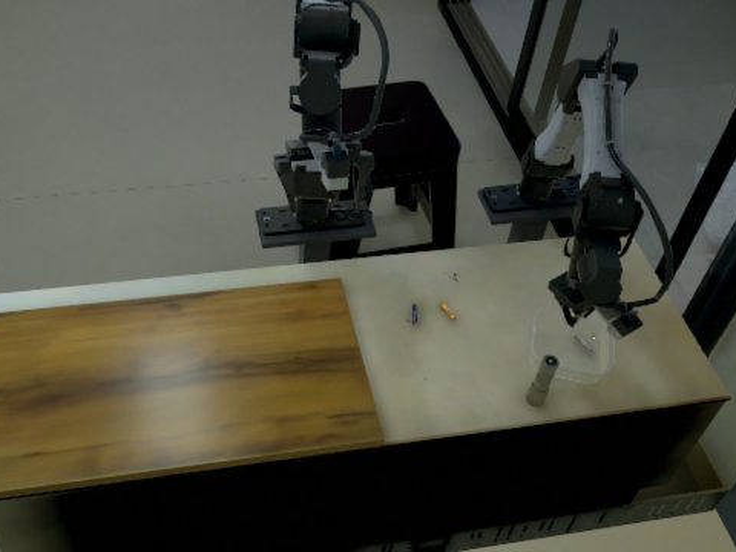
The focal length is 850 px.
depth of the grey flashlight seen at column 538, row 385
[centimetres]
139
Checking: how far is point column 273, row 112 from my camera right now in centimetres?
263
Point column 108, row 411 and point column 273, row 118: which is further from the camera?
point column 273, row 118
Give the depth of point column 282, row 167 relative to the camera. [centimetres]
120
